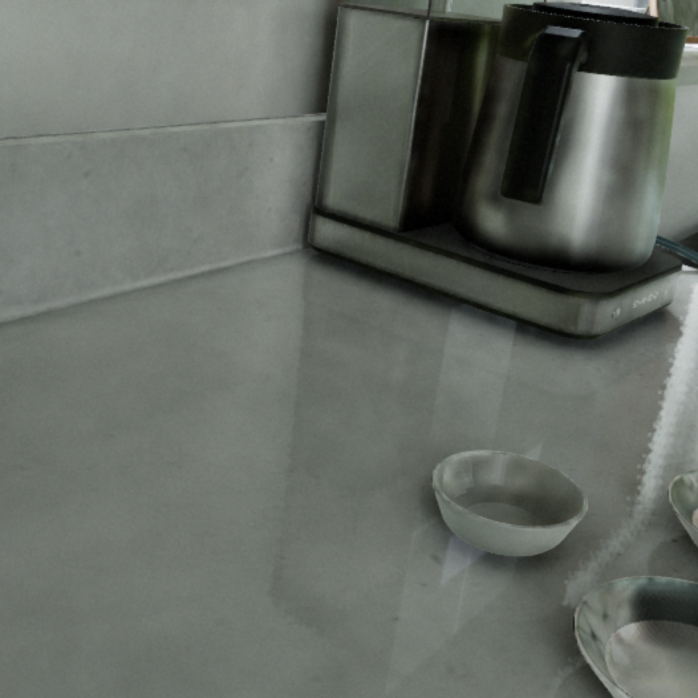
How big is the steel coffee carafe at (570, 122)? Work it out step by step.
Actual size ≈ 16.7 cm
Edges: (548, 267), (586, 18)
Size in pixels = √((586 - 548)² + (267 - 18)²) = 252 px
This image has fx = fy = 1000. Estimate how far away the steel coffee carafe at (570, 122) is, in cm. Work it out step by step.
Depth = focal length × actual size / size in pixels = 1000 × 16.7 / 252 = 66.3 cm
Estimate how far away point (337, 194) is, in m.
0.775
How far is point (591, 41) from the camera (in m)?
0.656
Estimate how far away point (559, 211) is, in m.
0.696
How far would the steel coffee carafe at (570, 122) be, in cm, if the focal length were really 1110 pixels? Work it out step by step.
Depth = focal length × actual size / size in pixels = 1110 × 16.7 / 252 = 73.6 cm
